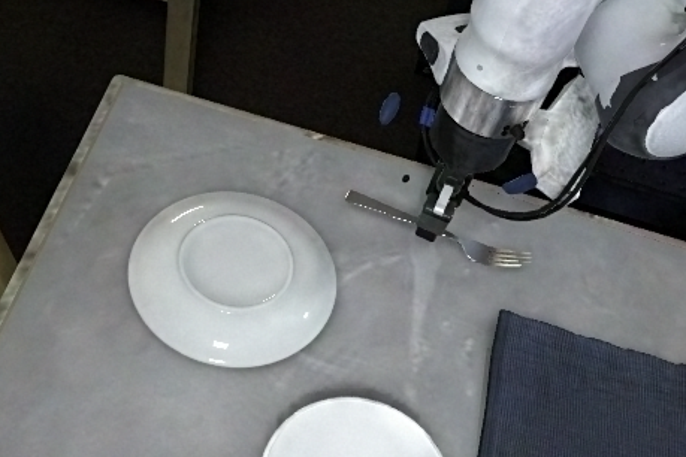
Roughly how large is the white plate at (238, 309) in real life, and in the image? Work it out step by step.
Physical size: about 19.4 cm
Edges: (128, 279), (336, 279)
Size in pixels = 336 - 128 = 208 px
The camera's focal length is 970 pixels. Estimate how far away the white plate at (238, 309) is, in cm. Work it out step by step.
Distance = focal length * physical size / size in pixels = 970 * 19.4 / 208 = 90.5 cm
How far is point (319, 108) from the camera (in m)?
2.096
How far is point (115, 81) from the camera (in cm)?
101.9
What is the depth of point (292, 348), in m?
0.882
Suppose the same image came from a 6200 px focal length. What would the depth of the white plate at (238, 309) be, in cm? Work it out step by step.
Distance = focal length * physical size / size in pixels = 6200 * 19.4 / 208 = 578.3 cm
